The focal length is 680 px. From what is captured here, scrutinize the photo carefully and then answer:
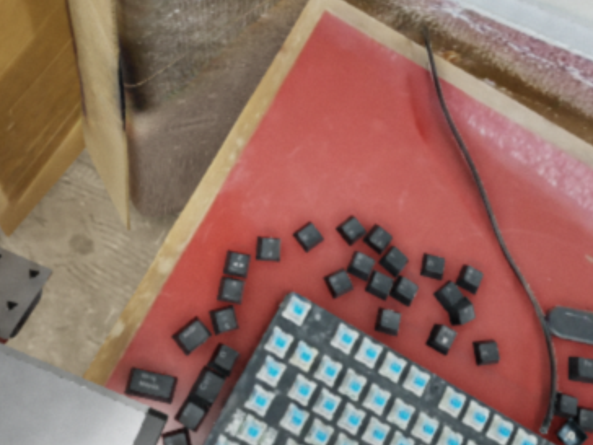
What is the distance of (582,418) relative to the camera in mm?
506

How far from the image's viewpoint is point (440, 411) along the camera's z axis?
1.558 ft

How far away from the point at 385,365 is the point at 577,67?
0.278 meters

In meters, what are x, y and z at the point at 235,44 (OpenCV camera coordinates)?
(-0.064, -0.185, 0.701)

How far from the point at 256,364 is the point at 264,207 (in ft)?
0.381

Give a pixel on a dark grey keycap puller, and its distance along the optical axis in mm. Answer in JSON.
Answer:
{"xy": [569, 320], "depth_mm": 528}

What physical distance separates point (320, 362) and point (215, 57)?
385 millimetres

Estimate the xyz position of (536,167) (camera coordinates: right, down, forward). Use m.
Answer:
(0.199, -0.046, 0.563)

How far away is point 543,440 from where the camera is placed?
482 millimetres

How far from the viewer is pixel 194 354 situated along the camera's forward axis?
472 millimetres

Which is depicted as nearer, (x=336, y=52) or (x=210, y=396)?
(x=210, y=396)

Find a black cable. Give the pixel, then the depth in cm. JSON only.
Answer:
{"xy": [452, 126], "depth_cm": 52.7}

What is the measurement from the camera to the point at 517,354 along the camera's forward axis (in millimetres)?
518

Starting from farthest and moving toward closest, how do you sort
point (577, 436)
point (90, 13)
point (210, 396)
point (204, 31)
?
point (90, 13)
point (204, 31)
point (577, 436)
point (210, 396)

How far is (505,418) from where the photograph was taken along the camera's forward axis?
1.579 feet

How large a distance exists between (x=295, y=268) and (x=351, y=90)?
15.4 centimetres

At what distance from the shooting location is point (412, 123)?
55.1 centimetres

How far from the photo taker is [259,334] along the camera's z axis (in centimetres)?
48.4
